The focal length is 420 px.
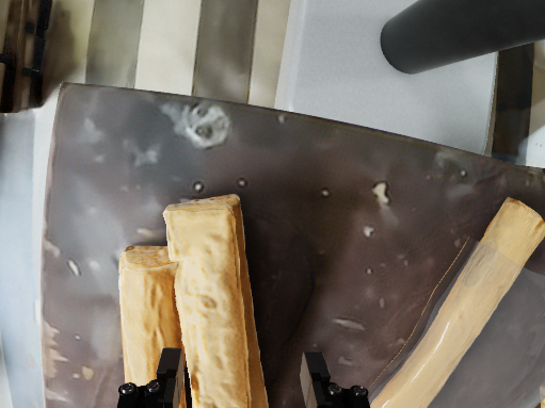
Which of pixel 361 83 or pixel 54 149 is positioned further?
pixel 361 83

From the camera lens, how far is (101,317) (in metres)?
0.25

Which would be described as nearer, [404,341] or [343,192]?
[343,192]

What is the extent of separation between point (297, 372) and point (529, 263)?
195 mm

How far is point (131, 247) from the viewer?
0.24 m

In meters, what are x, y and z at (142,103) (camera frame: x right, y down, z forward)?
(-0.076, -0.060, 0.232)

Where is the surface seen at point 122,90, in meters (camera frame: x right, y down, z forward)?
(-0.088, -0.068, 0.229)

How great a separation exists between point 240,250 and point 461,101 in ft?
2.56

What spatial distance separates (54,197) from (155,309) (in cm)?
9.9

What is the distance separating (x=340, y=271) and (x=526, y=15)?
377mm

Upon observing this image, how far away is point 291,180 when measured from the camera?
24.9 centimetres

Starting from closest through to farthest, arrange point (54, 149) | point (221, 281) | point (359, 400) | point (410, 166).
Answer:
point (359, 400) → point (221, 281) → point (54, 149) → point (410, 166)

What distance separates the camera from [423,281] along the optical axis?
269mm

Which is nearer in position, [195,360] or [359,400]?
[359,400]

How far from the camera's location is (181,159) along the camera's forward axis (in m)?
0.24

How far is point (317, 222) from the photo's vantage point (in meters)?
0.26

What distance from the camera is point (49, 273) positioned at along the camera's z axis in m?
0.24

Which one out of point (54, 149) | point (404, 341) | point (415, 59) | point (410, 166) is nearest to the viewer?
point (54, 149)

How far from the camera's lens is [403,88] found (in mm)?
817

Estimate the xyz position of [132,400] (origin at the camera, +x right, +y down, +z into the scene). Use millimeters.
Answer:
(-49, 70, 131)

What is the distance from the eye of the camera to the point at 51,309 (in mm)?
247

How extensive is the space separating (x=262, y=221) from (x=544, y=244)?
22.1cm

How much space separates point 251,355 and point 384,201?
0.13m
